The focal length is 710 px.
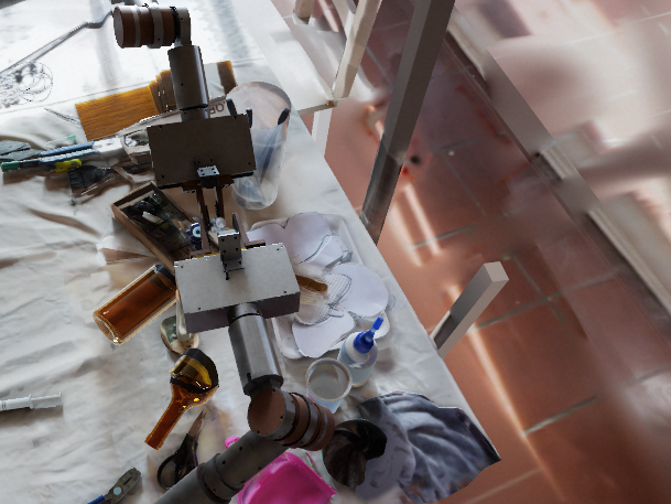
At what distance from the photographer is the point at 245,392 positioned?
805mm

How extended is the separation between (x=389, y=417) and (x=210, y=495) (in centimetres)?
41.8

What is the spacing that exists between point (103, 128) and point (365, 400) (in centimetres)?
79.0

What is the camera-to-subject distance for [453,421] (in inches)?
46.79

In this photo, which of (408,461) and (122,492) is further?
(408,461)

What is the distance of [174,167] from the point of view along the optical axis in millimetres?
989

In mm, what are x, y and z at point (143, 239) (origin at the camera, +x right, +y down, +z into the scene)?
(-357, -23, 1307)

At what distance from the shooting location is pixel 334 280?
4.297 ft

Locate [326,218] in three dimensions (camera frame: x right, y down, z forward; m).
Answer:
(-0.018, -0.065, 1.394)

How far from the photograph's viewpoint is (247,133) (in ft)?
3.328

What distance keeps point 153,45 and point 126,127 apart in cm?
53.1

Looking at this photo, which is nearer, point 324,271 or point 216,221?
point 216,221

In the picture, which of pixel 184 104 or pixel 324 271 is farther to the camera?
pixel 324 271

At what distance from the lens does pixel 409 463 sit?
1136 millimetres

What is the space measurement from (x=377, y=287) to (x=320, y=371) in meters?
0.228

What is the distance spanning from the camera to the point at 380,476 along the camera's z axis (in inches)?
43.90

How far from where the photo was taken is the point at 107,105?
1506mm
